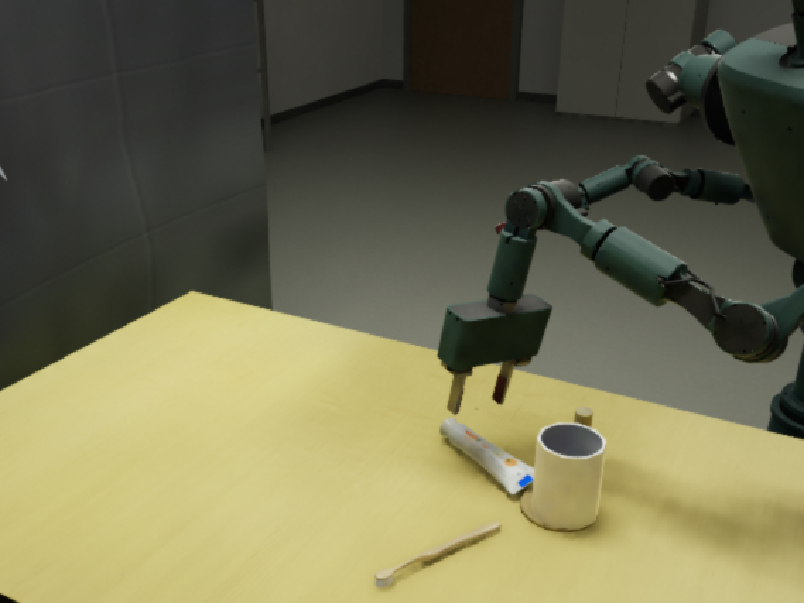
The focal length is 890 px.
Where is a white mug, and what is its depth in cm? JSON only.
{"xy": [571, 502], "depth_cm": 109.4}
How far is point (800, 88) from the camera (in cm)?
115.8
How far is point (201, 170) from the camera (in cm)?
222.8
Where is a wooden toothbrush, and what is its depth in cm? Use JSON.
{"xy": [387, 576], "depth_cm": 102.4}
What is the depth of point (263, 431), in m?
1.337
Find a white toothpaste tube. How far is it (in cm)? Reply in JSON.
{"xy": [507, 466], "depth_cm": 119.6}
